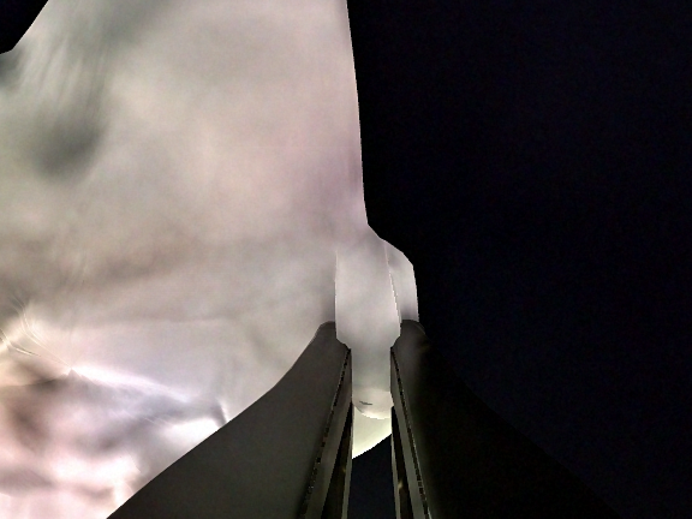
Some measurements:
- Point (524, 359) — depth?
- About 14.5 cm
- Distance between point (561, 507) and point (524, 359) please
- About 7.8 cm
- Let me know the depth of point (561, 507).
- About 6.8 cm
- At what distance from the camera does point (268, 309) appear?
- About 13.1 cm
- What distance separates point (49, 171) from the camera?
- About 12.6 cm
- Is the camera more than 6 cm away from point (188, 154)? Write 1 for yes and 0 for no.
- 1
